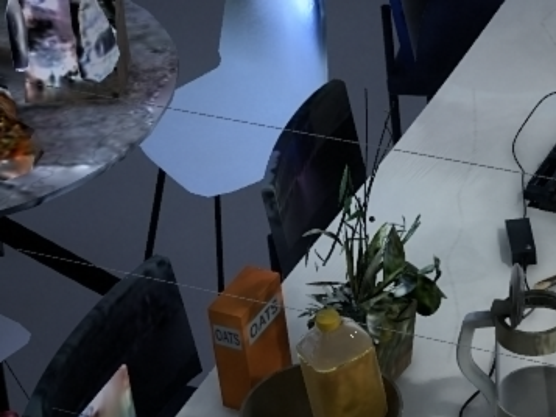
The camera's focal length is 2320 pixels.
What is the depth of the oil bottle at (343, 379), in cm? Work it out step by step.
True size ≈ 12.5 cm
Edge pixels: (307, 389), (379, 370)
Size in pixels = √((379 − 307)² + (389 − 370)²) = 74 px
Depth = focal length × true size / size in pixels = 2320 × 12.5 / 74 = 391.9 cm
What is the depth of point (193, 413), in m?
4.016
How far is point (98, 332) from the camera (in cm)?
419.0
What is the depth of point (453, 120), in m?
4.706
